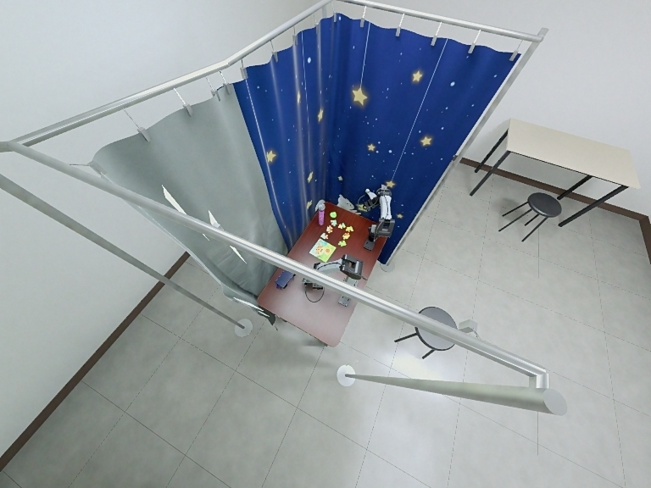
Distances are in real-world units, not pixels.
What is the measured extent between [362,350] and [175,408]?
1577 millimetres

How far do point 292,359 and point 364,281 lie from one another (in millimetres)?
1027

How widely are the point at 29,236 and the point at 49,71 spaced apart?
2.843 feet

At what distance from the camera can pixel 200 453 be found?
1671 millimetres

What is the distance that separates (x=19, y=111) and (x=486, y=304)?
3.52 meters

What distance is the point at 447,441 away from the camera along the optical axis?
175.4cm

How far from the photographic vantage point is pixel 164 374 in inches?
75.11

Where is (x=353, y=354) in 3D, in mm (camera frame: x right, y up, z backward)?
(247, -990, -2030)

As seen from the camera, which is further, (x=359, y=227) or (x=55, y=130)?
(x=359, y=227)

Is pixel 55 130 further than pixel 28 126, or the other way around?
pixel 28 126

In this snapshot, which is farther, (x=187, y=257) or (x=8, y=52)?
(x=187, y=257)

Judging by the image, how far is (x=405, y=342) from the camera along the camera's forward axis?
82.44 inches

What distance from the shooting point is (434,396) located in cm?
189.8

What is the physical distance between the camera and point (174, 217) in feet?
1.17

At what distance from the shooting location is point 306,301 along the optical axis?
149.9 cm

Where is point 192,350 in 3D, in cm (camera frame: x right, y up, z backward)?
(-117.1, -93.9, -200.2)

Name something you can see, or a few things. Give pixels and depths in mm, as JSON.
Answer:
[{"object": "mushroom puzzle board", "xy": [321, 252], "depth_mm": 1675}]

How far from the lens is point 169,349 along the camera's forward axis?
199.9cm
